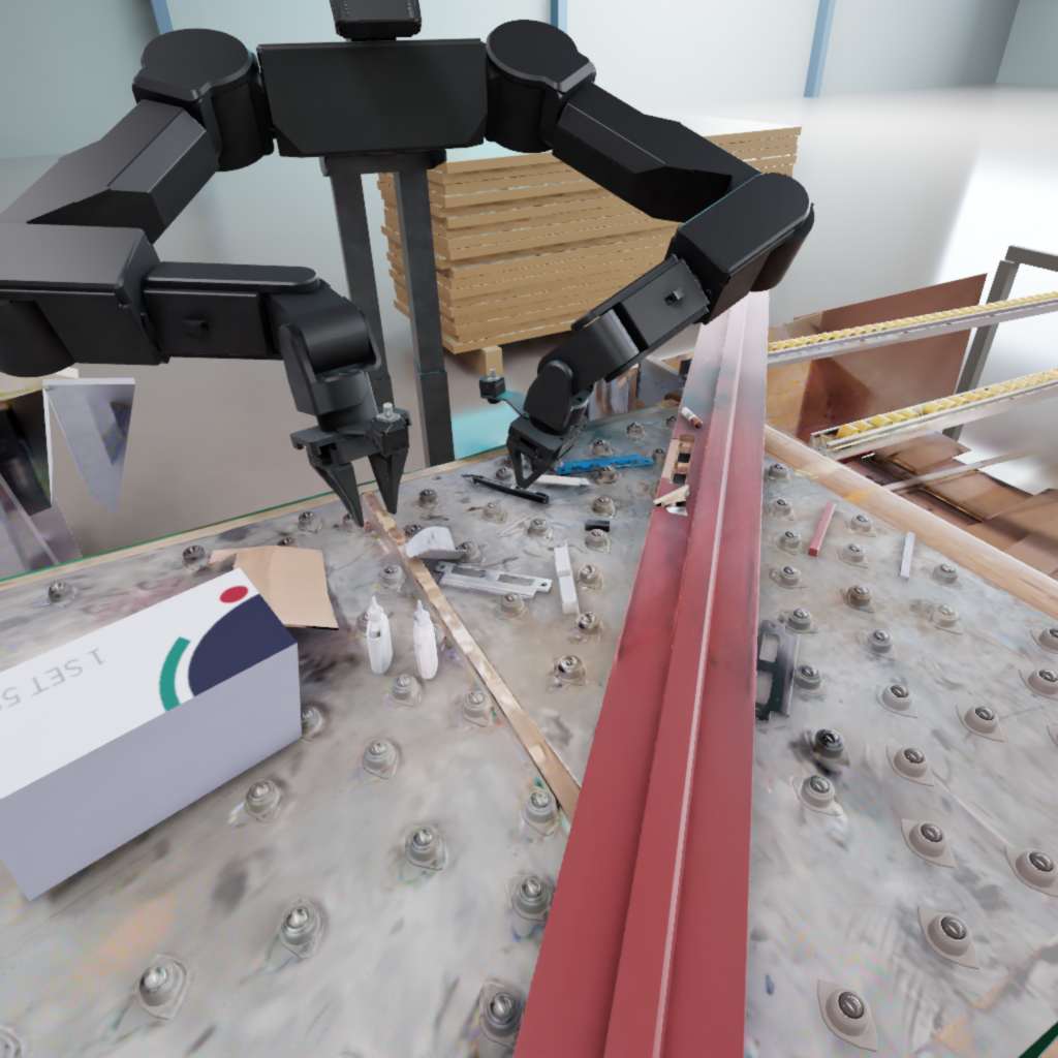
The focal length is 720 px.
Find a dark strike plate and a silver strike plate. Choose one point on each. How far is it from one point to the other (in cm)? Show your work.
Dark strike plate: pixel (776, 703), depth ≈ 68.5 cm
Silver strike plate: pixel (452, 579), depth ≈ 85.1 cm
Offset in the image plane ≈ 34.2 cm
Depth offset = 85.1 - 68.5 = 16.6 cm
Straight-line distance = √(offset in the image plane² + depth offset²) = √(34.2² + 16.6²) = 38.0 cm
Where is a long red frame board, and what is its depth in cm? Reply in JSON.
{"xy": [622, 912], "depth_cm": 49.2}
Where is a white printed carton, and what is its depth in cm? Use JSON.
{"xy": [163, 705], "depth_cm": 50.8}
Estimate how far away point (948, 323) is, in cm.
162.9
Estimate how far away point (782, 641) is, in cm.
75.4
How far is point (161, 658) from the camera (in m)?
0.53
